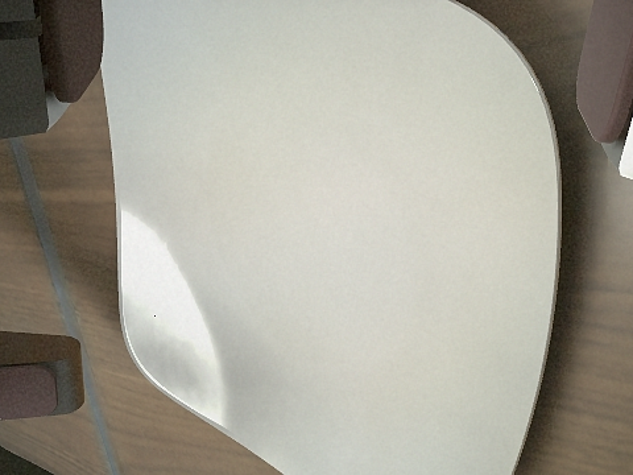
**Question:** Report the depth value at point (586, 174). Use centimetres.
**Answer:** 20.4cm.

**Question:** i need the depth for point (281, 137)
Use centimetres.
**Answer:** 27.5cm.

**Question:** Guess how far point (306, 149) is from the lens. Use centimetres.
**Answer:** 26.8cm.

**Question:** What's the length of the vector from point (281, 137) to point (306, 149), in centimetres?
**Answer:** 1.3cm.

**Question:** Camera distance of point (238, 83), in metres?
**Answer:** 0.279m.

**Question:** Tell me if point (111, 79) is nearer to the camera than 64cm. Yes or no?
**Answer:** Yes.

